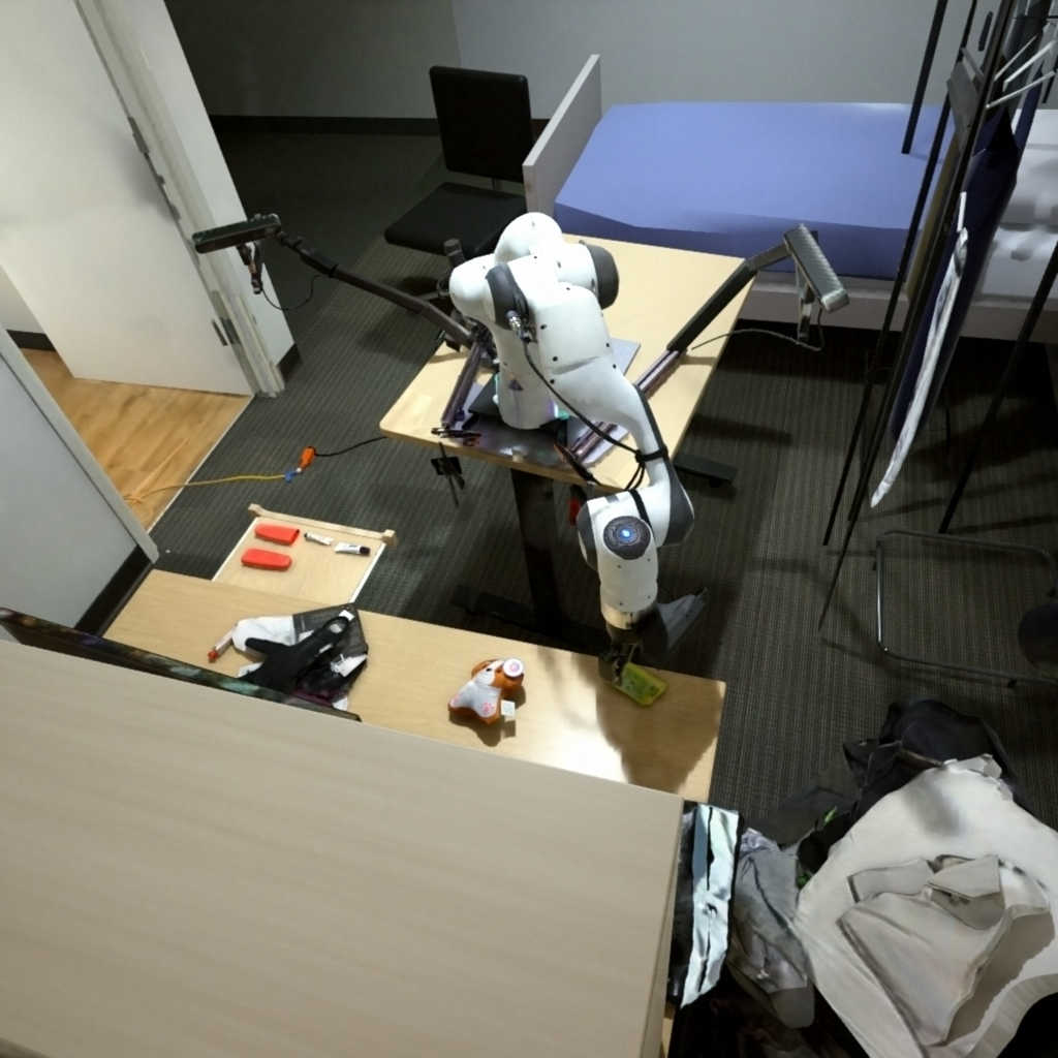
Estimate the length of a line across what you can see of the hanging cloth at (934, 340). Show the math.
Physical size ≈ 50.6 cm
Endpoints: (884, 494), (968, 237)
Size in the image = √((968 − 884)² + (494 − 237)²) = 270 px
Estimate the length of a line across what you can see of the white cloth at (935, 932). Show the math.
Physical size ≈ 33.5 cm
Endpoints: (875, 972), (1027, 873)
Size in the image = √((1027 − 875)² + (972 − 873)²) = 181 px
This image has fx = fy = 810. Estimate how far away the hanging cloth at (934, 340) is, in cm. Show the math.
Distance = focal length × physical size ÷ size in the image = 810 × 50.6 ÷ 270 = 151.8 cm
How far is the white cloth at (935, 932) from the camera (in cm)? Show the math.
Distance = focal length × physical size ÷ size in the image = 810 × 33.5 ÷ 181 = 149.9 cm
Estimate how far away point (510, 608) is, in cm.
244.0
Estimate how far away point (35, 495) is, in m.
2.319
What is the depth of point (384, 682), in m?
1.501
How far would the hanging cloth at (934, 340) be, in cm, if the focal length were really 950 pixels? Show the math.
Distance = focal length × physical size ÷ size in the image = 950 × 50.6 ÷ 270 = 178.0 cm
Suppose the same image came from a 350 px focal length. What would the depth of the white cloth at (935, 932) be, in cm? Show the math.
Distance = focal length × physical size ÷ size in the image = 350 × 33.5 ÷ 181 = 64.8 cm
